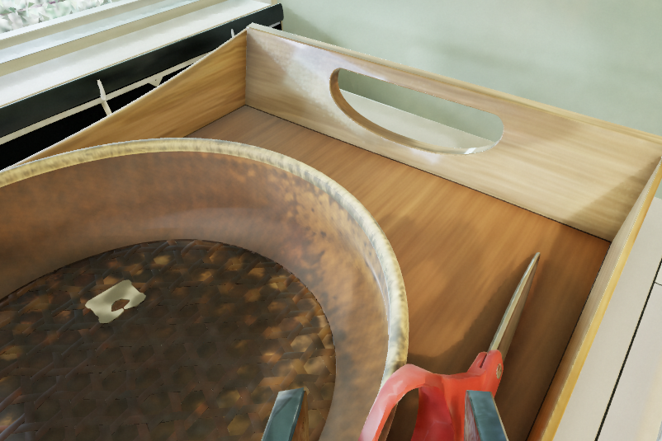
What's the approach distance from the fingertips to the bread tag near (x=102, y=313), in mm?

112

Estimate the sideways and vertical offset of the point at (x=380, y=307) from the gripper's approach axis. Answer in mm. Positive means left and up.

2, -12

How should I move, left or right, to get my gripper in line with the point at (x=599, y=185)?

right

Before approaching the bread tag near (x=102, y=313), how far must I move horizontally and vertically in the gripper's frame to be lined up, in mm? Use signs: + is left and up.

142, -20

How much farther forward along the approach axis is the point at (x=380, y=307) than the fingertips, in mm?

100

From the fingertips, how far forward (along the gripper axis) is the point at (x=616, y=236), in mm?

171

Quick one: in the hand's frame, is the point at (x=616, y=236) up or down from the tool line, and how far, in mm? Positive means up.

3

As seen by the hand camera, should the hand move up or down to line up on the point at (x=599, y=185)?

up

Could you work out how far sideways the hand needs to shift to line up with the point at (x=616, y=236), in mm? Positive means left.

-142

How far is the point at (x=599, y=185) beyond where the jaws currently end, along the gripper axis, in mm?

180

